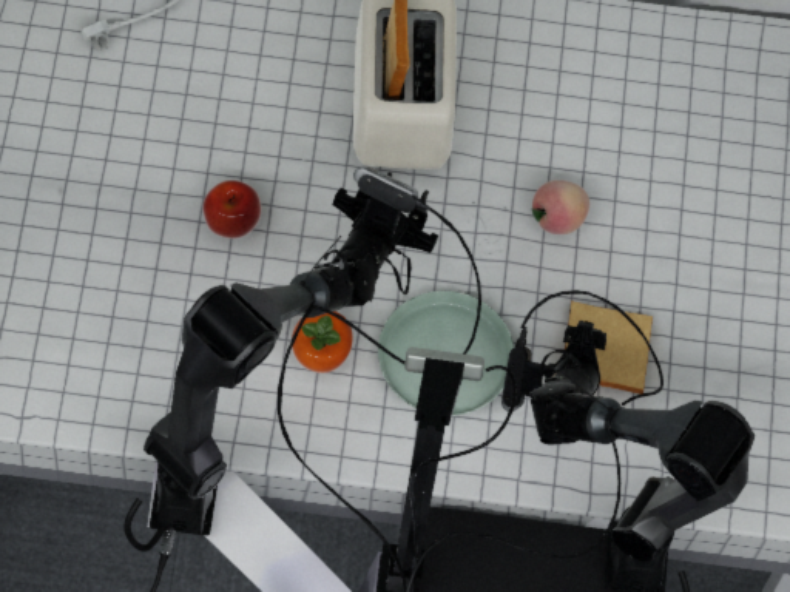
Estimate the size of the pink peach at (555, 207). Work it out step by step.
Actual size ≈ 7.8 cm
Endpoints: (532, 207), (589, 207)
Apparent size = 589 - 532 = 57 px
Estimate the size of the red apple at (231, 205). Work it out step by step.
Actual size ≈ 7.9 cm
Endpoints: (231, 180), (231, 238)
Apparent size = 238 - 180 = 58 px
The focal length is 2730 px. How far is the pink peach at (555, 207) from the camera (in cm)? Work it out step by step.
Depth = focal length * actual size / apparent size = 2730 * 7.8 / 57 = 373.6 cm
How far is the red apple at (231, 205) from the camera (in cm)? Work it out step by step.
Depth = focal length * actual size / apparent size = 2730 * 7.9 / 58 = 371.8 cm
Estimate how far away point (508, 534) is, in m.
3.588
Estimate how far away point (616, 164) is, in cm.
383.6
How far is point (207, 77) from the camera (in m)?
3.855
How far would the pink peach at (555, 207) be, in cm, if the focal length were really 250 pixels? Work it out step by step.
Depth = focal length * actual size / apparent size = 250 * 7.8 / 57 = 34.2 cm
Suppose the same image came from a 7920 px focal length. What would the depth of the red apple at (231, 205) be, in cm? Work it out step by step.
Depth = focal length * actual size / apparent size = 7920 * 7.9 / 58 = 1078.8 cm
